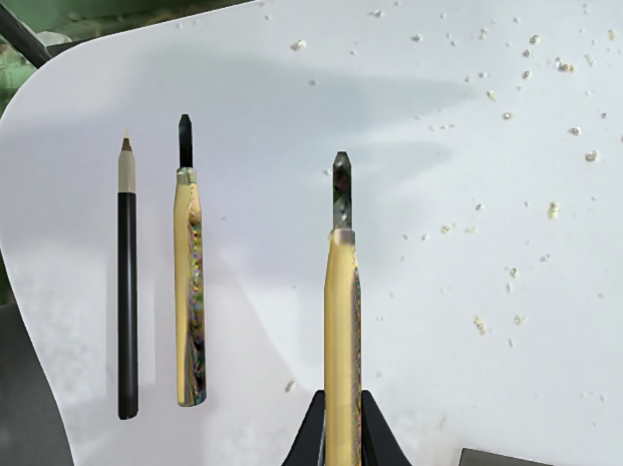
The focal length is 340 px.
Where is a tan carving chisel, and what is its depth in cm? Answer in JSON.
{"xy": [193, 272], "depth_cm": 15.8}
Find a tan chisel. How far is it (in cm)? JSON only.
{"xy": [339, 420], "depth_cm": 10.7}
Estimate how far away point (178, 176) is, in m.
0.163
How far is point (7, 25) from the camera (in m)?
0.309
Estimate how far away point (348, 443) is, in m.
0.107
